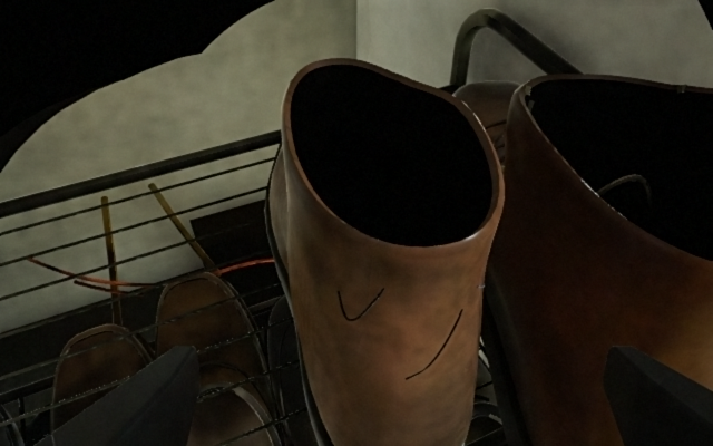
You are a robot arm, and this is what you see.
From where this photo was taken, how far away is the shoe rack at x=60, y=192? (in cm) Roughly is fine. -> 41 centimeters
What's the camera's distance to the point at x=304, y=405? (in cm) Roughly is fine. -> 43 centimeters
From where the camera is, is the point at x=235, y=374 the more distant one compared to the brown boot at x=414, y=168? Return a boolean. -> true
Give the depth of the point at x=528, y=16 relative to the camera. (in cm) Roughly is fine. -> 42 centimeters
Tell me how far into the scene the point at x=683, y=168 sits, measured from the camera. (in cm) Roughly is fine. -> 24 centimeters
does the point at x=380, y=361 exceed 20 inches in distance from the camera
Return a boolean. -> false
